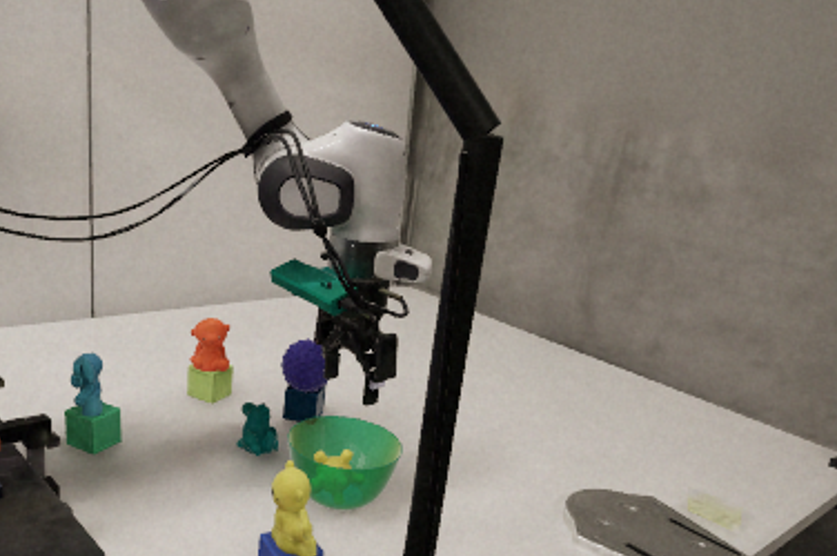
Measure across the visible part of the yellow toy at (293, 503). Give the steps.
Real size ≈ 9.0 cm
Opposite edges: (293, 467), (293, 553)
Size in the image = 553 - 467 = 86 px
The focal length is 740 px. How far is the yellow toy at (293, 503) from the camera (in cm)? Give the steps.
Depth = focal length · real size / size in the image = 740 · 9.0 / 86 = 77.4 cm
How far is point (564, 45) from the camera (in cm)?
163.5
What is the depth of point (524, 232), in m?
1.791
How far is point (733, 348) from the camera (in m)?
1.455
